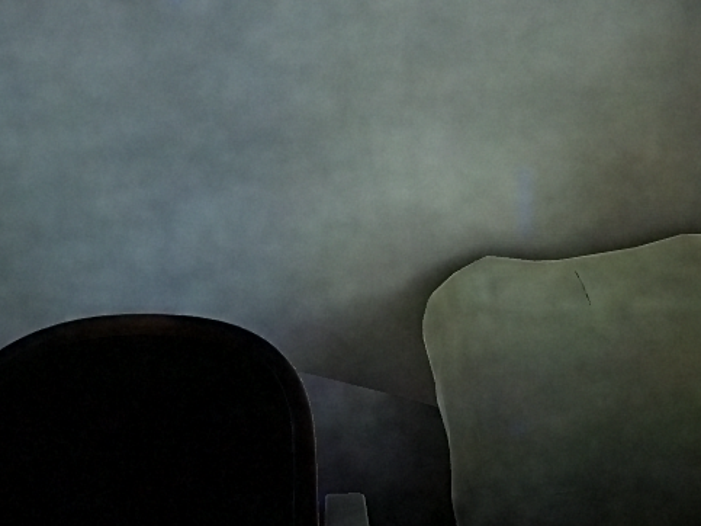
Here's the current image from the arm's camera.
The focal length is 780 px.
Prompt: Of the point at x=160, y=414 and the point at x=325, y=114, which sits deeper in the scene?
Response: The point at x=325, y=114 sits farther back.

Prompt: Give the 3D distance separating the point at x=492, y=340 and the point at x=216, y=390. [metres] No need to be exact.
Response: Best guess: 0.26 m.

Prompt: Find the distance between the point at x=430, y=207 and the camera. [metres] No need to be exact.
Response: Roughly 0.46 m.

